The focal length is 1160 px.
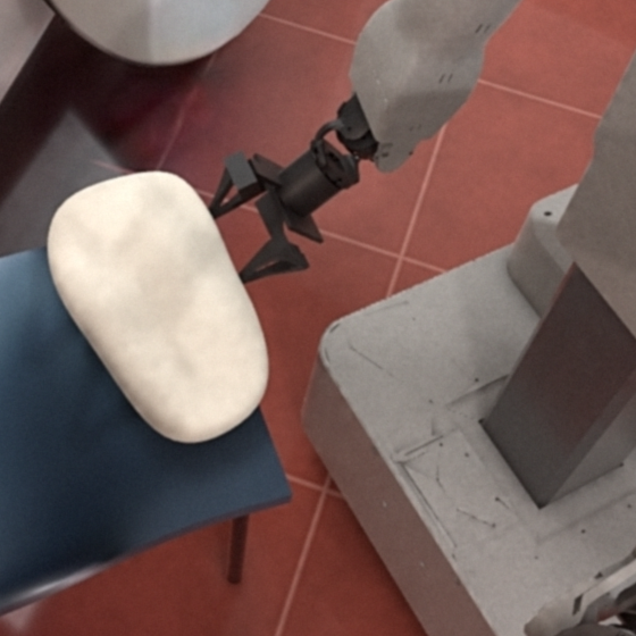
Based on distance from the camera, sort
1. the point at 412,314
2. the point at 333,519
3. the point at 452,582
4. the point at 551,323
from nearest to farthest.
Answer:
the point at 551,323 < the point at 452,582 < the point at 412,314 < the point at 333,519

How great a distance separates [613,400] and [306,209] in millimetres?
367

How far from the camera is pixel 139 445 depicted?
1182mm

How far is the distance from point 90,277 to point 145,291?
0.061 meters

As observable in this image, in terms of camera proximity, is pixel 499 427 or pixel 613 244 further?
pixel 499 427

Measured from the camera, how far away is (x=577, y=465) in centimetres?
124.0

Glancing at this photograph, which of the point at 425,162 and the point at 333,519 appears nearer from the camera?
the point at 333,519

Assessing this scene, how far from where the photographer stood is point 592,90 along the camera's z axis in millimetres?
2023

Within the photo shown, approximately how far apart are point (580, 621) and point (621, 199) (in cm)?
51.9

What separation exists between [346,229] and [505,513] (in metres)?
0.619

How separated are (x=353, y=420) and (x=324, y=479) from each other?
0.234 m

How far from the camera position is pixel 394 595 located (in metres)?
1.515

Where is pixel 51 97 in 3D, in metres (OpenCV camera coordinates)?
(-0.434, -0.361, 1.862)

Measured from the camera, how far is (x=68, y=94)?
186.9 centimetres

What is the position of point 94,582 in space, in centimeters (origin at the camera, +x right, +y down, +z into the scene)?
(-28.2, 33.4, 146.8)

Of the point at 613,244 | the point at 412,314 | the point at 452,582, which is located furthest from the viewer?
the point at 412,314

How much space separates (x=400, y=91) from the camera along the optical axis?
1.082 metres

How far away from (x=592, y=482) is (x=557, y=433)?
15.7 centimetres

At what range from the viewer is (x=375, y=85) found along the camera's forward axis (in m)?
1.116

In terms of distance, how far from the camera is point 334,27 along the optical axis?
2.023m

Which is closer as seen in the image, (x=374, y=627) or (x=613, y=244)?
(x=613, y=244)

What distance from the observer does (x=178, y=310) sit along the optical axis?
119.8 cm

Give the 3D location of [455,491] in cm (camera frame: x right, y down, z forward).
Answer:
(15.3, 19.3, 132.6)
